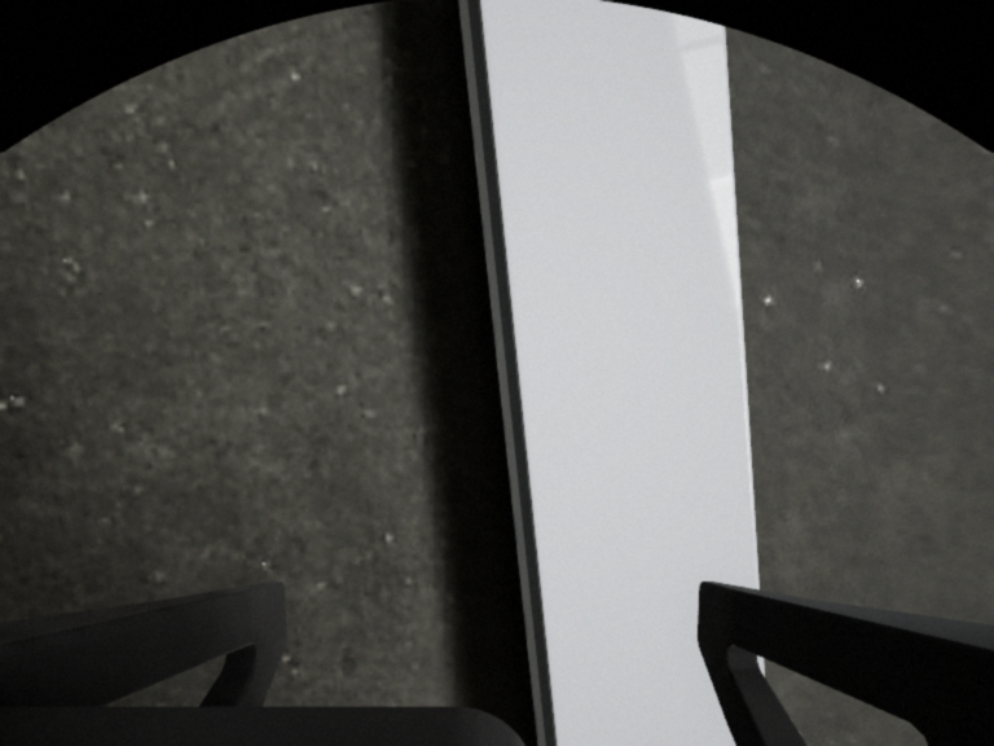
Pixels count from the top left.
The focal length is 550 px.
| the spot at pixel (599, 320) offset from gripper (L/R) | Right 3.1 centimetres |
| wrist cam up-down from the gripper axis to the spot at pixel (724, 433) | Up 2.8 centimetres |
| finger alignment to the spot at pixel (596, 141) | Right 2.9 centimetres; up 11.3 centimetres |
| the spot at pixel (724, 433) horizontal side vs hand | Right |
| the spot at pixel (596, 141) forward separation from fingertips along the approach axis | 4.8 centimetres |
| fingertip advance needed to reach the spot at pixel (599, 320) | 4.8 centimetres |
| Up or down in image to aim the jaws at the spot at pixel (599, 320) | Up |
| remaining stroke from the jaw tips to the spot at pixel (724, 433) | 5.4 centimetres |
